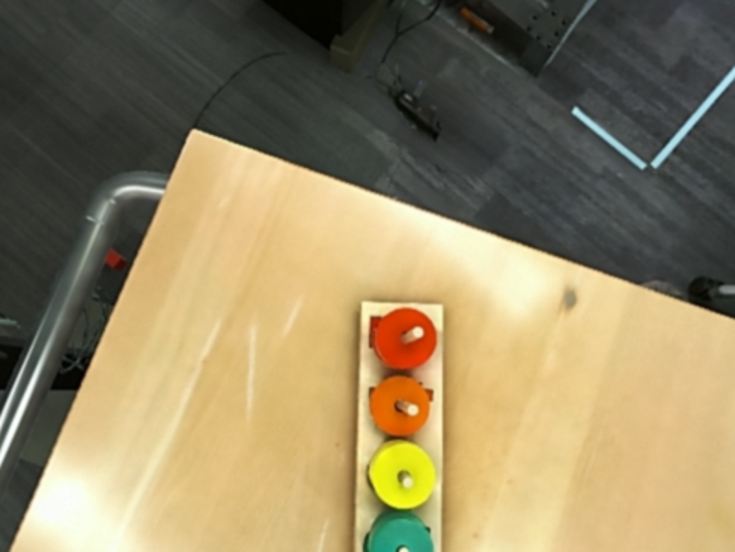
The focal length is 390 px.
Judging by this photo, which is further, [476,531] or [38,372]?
[38,372]

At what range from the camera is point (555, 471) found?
25.3cm

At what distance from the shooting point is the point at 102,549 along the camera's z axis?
0.215 m

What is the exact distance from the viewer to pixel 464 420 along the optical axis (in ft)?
0.840

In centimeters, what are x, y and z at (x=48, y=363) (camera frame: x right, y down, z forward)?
(-23.9, 6.5, 26.6)

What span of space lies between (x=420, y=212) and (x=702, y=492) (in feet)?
0.859

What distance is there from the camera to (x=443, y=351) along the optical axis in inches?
10.51

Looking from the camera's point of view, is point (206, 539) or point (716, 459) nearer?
point (206, 539)

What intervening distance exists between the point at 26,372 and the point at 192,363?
5.12 inches

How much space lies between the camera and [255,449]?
240 mm

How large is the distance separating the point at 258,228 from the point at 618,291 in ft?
0.829

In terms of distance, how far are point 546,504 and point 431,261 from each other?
0.177 m

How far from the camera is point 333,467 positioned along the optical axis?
0.241 metres

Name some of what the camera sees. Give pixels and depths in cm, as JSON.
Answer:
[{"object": "yellow disc", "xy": [395, 495], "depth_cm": 21.1}, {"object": "green disc", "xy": [405, 531], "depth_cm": 20.6}, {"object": "red disc", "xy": [395, 356], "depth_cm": 23.2}]

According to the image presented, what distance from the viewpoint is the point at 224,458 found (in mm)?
236

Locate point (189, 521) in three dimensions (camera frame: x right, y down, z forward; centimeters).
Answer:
(-11.6, 15.9, 22.4)

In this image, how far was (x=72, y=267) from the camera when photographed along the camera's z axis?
0.917 feet
